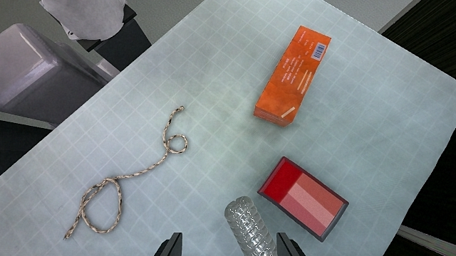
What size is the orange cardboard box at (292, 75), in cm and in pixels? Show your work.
Physical span: about 23.7 cm
Edge pixels: (269, 121), (315, 31)
Span in pixels = sqrt((315 - 269)^2 + (121 - 31)^2) = 101 px
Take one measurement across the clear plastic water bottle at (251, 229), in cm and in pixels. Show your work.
Physical span: about 5.8 cm
Edge pixels: (235, 238), (264, 223)
Span in pixels = sqrt((264 - 235)^2 + (238 - 223)^2) = 33 px
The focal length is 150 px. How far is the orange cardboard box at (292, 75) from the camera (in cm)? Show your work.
Depth = focal length * physical span / span in pixels = 150 * 23.7 / 101 = 35.2 cm
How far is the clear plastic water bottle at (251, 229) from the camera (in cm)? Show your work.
Depth = focal length * physical span / span in pixels = 150 * 5.8 / 33 = 26.4 cm
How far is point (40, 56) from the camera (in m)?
0.408
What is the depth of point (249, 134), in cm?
35.9
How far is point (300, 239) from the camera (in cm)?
31.0
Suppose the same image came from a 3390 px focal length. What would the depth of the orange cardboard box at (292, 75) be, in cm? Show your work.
Depth = focal length * physical span / span in pixels = 3390 * 23.7 / 101 = 795.5 cm
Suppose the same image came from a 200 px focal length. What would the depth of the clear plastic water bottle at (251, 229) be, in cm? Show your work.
Depth = focal length * physical span / span in pixels = 200 * 5.8 / 33 = 35.2 cm
